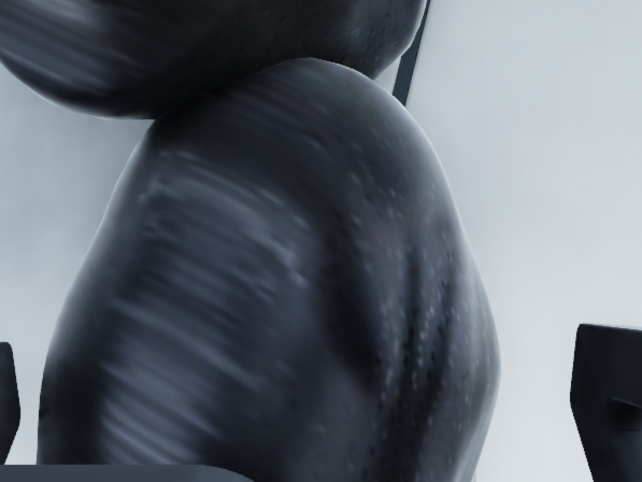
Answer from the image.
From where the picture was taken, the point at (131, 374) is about 96 millimeters away.
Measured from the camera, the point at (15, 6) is 117 millimeters away.
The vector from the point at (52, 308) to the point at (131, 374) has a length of 96 millimeters.
